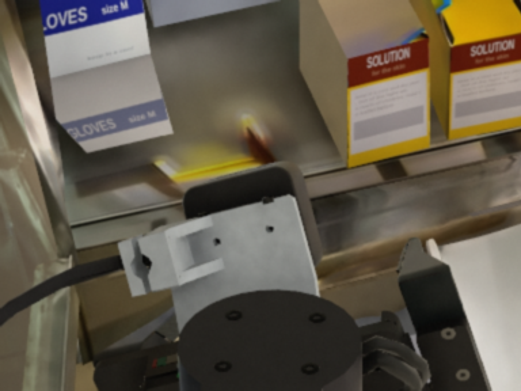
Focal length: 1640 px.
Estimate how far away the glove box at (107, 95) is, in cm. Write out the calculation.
Real size ~ 5.2 cm
Edges: (100, 66), (119, 144)
Apparent size = sqrt((119 - 100)**2 + (144 - 66)**2) = 80 px
Distance from the camera = focal length * real size / apparent size = 1640 * 5.2 / 80 = 106.6 cm
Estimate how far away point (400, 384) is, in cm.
61.0
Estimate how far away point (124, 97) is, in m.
1.069
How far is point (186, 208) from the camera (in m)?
0.592
